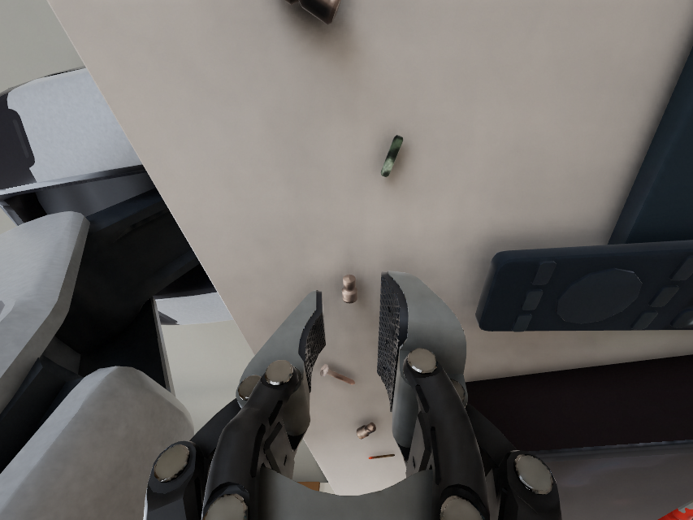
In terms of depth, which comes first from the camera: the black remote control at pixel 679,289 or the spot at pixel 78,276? black remote control at pixel 679,289
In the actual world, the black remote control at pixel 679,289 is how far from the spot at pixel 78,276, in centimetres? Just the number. 65.6
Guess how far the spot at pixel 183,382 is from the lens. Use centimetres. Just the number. 163.9
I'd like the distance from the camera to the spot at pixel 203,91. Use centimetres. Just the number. 9.3
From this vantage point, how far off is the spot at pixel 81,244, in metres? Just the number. 0.393
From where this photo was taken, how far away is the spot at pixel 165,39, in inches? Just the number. 3.4
